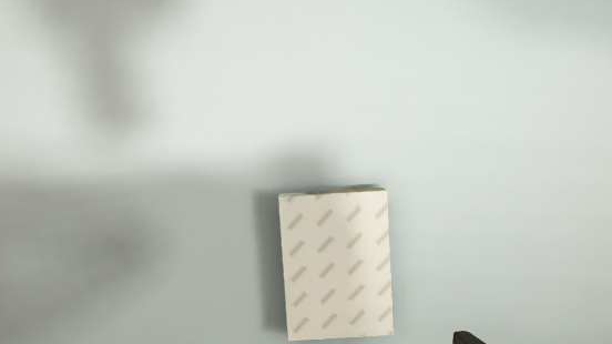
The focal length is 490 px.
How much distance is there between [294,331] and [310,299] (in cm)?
1.3

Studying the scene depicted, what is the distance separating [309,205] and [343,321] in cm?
4.1

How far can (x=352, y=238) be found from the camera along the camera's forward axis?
164mm

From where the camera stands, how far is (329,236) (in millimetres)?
164

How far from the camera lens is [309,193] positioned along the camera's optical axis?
0.544 ft

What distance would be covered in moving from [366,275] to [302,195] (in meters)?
0.04

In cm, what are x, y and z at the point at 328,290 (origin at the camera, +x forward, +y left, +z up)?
(16.6, -0.8, -4.0)

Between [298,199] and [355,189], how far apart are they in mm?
21

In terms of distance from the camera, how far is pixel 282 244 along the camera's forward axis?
6.45 inches

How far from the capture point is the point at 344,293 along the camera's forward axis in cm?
16.6

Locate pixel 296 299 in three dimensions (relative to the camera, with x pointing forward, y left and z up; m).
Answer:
(0.166, 0.003, -0.043)

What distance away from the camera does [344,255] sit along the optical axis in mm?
164

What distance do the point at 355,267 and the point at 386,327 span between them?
0.077 ft

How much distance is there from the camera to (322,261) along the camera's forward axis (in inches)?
6.48

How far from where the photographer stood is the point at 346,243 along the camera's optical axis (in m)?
0.16

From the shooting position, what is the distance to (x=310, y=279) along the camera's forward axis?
165 millimetres

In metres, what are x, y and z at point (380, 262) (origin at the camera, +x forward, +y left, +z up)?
(0.165, -0.025, -0.030)
